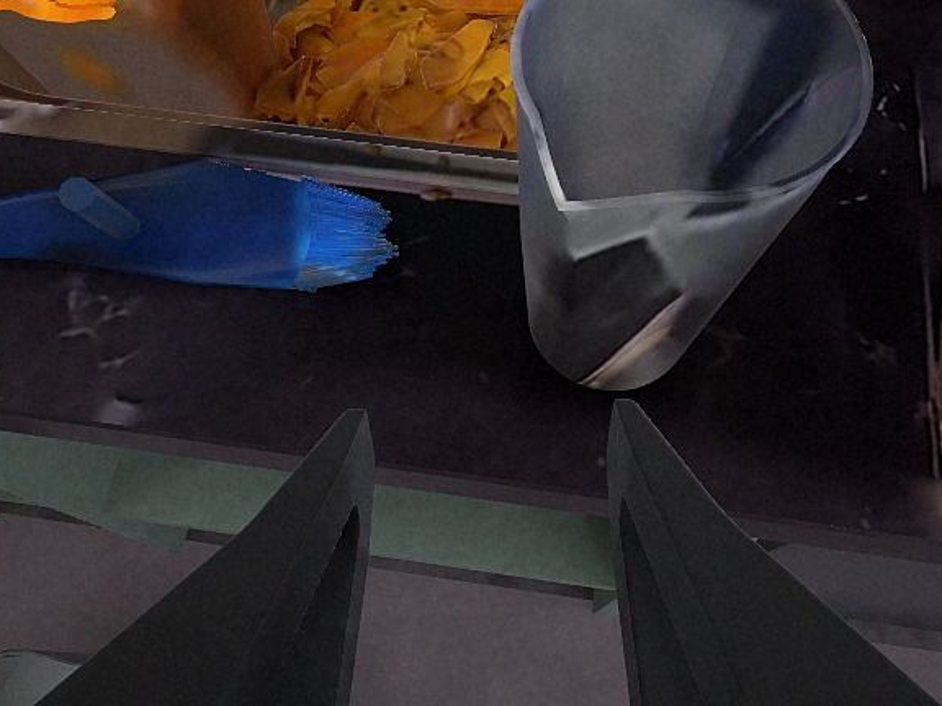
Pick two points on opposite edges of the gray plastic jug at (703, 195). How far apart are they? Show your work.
True span ≈ 8.0 cm
Edge pixels: (518, 195), (809, 195)
Apparent span = 809 − 518 = 291 px
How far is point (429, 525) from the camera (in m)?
0.886
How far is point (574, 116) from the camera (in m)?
0.261
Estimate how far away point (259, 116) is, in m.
0.519
